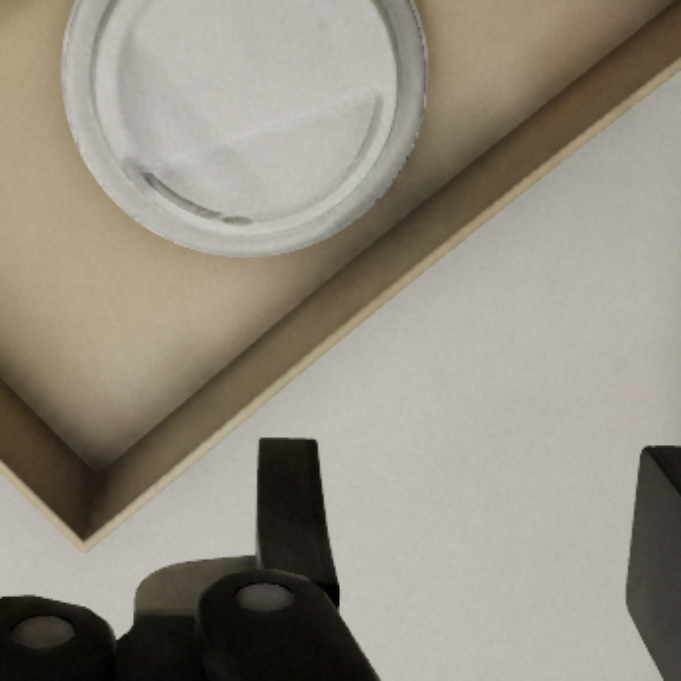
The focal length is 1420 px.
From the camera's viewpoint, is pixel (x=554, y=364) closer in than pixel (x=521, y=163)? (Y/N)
N

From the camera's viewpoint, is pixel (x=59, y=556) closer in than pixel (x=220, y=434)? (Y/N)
N

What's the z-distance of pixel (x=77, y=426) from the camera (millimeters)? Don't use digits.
three hundred eighty-six millimetres

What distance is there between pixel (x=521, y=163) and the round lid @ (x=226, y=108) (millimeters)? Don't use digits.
seventy-two millimetres

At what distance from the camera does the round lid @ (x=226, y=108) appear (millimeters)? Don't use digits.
three hundred forty millimetres

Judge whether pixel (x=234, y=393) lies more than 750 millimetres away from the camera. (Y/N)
N

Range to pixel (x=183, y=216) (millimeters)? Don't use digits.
three hundred forty-eight millimetres

